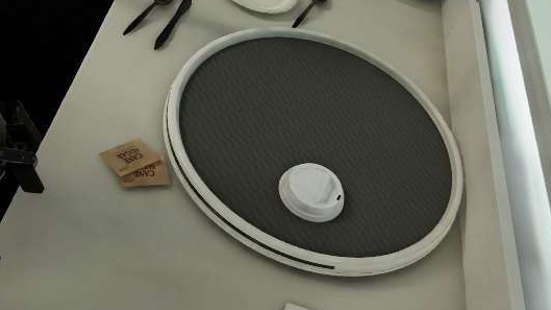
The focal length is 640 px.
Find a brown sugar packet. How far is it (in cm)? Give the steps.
Location: (156, 172)
Edges: (121, 180), (166, 169)
Span in pixels = sqrt((166 - 121)**2 + (180 - 169)**2) = 46 px
Real span ~ 5.9 cm
Depth = focal length * real span / span in pixels = 640 * 5.9 / 46 = 82.1 cm
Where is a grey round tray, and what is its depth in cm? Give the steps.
Location: (291, 111)
Edges: (173, 81), (453, 221)
Span in pixels = sqrt((453 - 173)**2 + (221 - 81)**2) = 313 px
Real span ~ 44.7 cm
Depth = focal length * real span / span in pixels = 640 * 44.7 / 313 = 91.4 cm
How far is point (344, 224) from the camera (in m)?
0.858
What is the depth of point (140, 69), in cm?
93.8
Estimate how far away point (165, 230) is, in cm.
78.6
